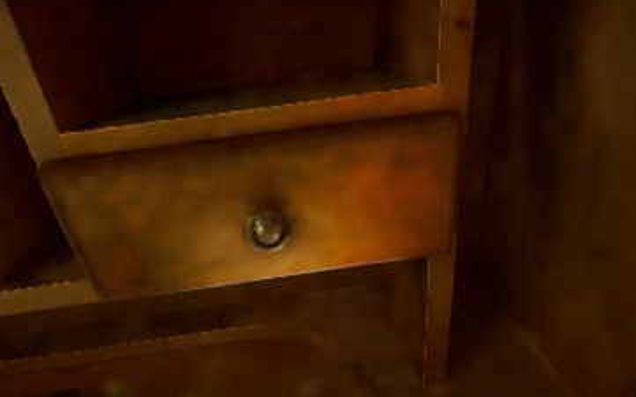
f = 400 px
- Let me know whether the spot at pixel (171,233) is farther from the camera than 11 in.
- No
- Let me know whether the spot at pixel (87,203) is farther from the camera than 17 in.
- No
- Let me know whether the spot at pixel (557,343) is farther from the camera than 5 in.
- Yes
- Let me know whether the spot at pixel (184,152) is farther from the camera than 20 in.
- No
